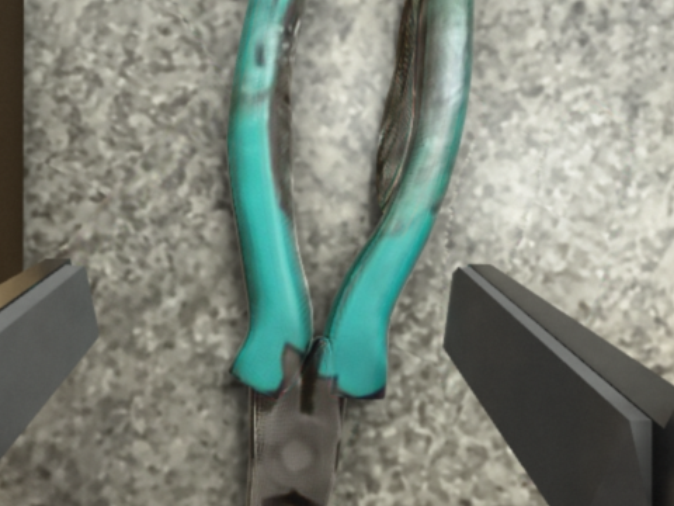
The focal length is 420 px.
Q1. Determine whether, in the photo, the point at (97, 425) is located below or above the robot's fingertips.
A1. Below

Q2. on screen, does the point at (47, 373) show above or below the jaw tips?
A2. Below

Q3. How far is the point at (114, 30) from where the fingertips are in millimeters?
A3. Approx. 103 mm

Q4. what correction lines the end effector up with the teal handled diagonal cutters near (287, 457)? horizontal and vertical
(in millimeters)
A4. 2 mm right and 50 mm down

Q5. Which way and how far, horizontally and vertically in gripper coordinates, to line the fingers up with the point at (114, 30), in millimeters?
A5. 46 mm left and 52 mm up

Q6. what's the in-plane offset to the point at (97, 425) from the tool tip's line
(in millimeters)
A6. 52 mm left and 50 mm down

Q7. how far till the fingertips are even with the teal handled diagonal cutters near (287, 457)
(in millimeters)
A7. Approx. 12 mm

